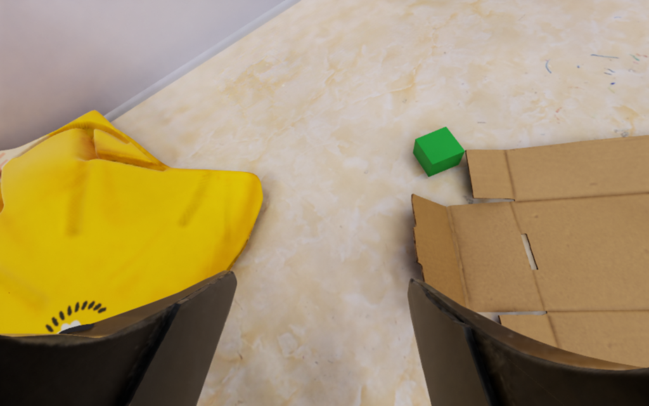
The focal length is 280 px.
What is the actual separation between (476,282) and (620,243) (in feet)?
0.371

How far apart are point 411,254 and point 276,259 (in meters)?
0.122

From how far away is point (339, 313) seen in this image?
235 mm

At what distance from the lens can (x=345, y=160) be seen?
0.298m

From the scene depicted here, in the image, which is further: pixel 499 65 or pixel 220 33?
pixel 220 33

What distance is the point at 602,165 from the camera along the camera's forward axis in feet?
0.790

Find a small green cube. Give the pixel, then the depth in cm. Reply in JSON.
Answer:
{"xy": [431, 157], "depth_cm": 25.5}

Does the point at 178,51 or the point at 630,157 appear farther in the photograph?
the point at 178,51

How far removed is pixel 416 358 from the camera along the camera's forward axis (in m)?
0.212

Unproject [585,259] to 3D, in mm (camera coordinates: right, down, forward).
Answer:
(202, 43, 219)

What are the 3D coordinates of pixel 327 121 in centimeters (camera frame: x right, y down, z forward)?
(0.3, -9.4, 32.5)

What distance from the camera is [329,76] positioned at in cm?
35.6

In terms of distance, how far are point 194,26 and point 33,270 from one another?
361 mm

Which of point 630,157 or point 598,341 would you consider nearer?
point 598,341

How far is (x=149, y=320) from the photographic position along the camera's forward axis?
0.269ft

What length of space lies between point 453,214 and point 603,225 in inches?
4.42

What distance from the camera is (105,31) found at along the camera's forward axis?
0.352 m

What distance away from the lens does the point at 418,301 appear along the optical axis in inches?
5.06
